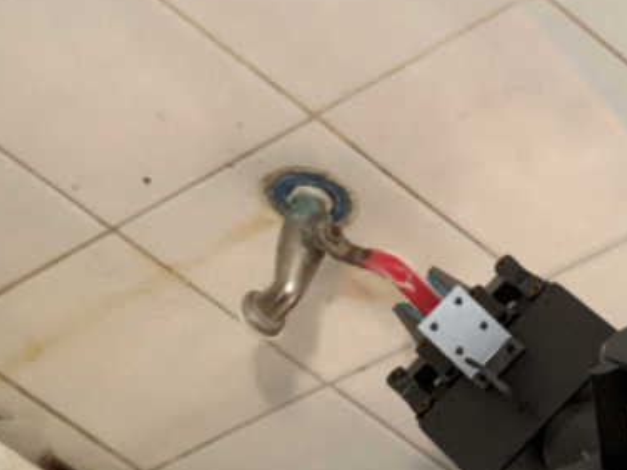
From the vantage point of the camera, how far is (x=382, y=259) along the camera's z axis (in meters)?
1.722

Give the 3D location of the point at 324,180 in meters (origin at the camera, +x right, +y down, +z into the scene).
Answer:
(0.005, -0.027, 1.746)

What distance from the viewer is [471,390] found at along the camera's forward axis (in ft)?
5.297

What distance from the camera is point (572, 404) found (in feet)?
5.074

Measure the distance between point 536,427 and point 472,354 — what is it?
0.079 meters

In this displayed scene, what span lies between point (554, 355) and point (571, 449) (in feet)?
0.269

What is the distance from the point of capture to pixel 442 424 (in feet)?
5.289

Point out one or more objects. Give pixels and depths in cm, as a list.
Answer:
- metal tap (290, 270): 172.6 cm

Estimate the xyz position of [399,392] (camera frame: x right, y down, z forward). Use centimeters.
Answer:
(4.0, 7.4, 167.1)

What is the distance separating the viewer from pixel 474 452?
157.2 cm

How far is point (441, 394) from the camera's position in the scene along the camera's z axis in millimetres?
1650

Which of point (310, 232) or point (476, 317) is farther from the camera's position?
point (310, 232)

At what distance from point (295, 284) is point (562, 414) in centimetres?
22.3

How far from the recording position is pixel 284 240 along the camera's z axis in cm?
173.4

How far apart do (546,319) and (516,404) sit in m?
0.059

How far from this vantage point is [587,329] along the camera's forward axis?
1576 millimetres

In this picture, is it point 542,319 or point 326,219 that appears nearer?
point 542,319

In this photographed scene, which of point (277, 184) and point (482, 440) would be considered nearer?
point (482, 440)
